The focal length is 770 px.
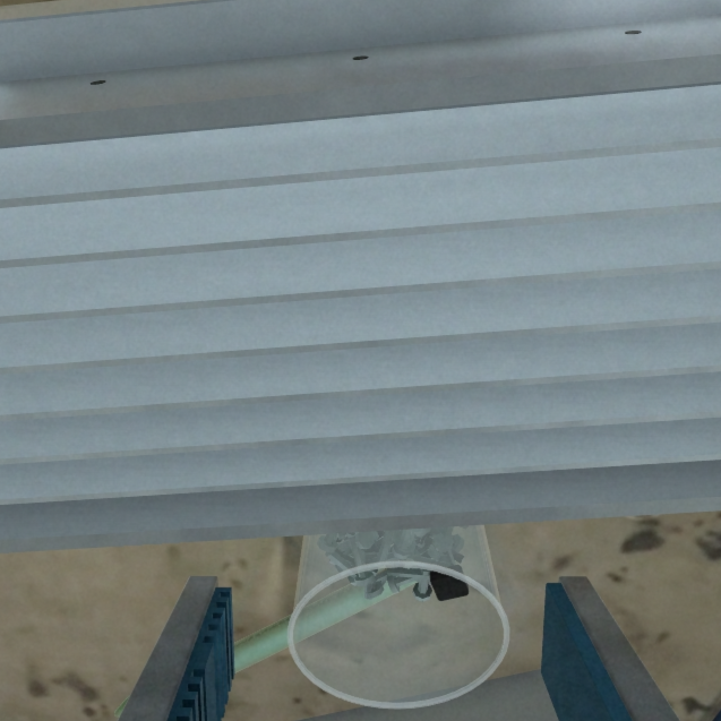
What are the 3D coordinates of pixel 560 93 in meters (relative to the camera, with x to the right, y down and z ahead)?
(0.027, -0.036, 0.103)

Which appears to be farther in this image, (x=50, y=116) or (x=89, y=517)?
(x=89, y=517)

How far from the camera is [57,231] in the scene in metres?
0.13

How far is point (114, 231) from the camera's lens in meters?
0.12

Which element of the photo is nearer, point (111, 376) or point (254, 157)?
point (254, 157)

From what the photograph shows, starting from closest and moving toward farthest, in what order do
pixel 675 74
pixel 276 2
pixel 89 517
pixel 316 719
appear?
pixel 675 74, pixel 276 2, pixel 89 517, pixel 316 719

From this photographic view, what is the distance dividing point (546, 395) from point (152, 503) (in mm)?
79

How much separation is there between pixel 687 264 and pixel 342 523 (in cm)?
7.5

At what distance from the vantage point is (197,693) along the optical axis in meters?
0.12

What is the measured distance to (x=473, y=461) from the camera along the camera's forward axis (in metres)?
0.14

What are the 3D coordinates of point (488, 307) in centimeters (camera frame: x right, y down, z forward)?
(2.2, -0.9, 13.1)

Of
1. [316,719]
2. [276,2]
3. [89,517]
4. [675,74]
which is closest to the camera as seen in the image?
[675,74]

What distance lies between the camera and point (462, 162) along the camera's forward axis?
0.360 feet

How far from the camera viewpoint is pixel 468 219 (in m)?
0.12

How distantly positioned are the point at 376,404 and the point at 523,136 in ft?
0.18

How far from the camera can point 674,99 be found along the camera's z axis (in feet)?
0.41

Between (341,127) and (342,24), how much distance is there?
16 millimetres

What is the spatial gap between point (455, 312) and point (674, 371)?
3.7cm

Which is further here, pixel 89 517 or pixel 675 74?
pixel 89 517

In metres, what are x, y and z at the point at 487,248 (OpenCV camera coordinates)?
(0.021, -0.019, 0.128)

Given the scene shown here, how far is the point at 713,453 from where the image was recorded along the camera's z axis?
0.14 metres

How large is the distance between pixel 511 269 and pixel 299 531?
0.06 metres

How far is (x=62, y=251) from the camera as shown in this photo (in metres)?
0.12
